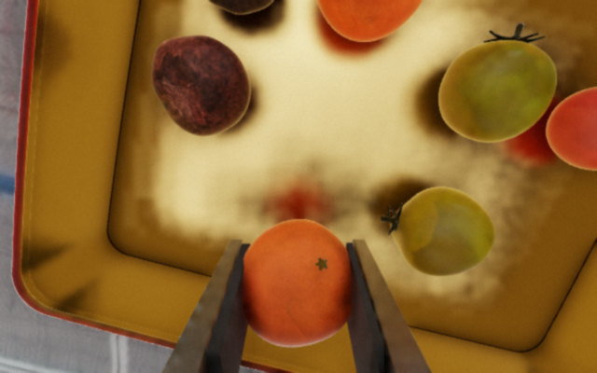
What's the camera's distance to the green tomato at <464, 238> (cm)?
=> It's about 9.9 cm away.
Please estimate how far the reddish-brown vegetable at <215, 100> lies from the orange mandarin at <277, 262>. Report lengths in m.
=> My estimate is 0.060 m.
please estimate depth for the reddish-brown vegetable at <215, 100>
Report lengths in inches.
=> Somewhere near 3.8 in.
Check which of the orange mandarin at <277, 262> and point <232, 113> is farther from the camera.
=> That would be point <232, 113>.
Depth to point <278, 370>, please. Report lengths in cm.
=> That's 9.6 cm.
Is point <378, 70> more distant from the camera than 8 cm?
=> yes
